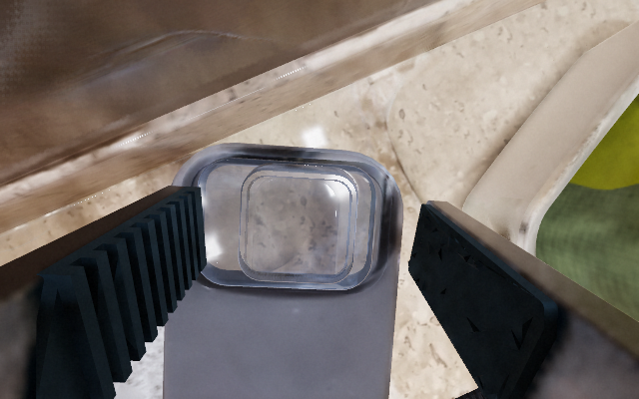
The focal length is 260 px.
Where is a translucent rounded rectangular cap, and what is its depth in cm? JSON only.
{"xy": [292, 222], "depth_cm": 8.5}
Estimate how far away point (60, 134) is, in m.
0.148
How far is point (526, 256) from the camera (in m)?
0.045
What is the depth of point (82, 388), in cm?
3.7
